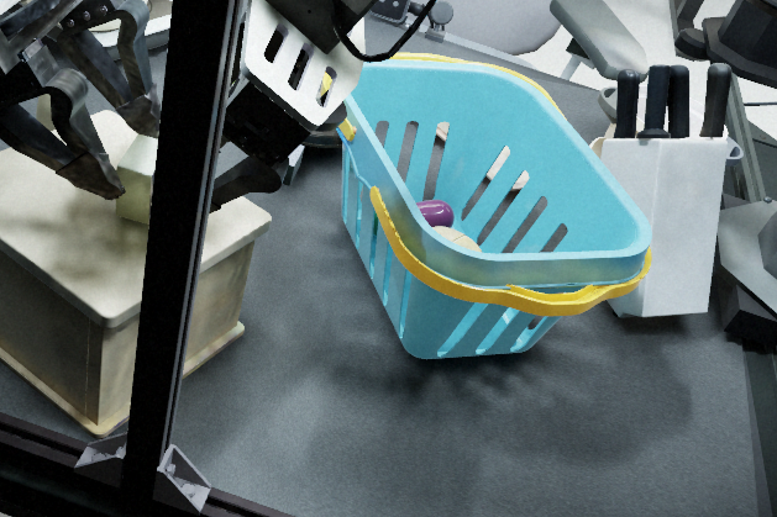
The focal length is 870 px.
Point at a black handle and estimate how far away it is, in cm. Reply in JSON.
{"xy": [656, 73], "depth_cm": 66.0}
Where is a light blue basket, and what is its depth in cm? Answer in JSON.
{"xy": [470, 314], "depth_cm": 68.3}
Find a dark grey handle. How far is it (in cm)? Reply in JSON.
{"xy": [722, 80], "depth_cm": 66.7}
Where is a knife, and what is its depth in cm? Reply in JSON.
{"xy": [625, 99], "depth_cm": 69.3}
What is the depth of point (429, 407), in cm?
60.6
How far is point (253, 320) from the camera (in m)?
0.632
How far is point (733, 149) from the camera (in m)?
0.879
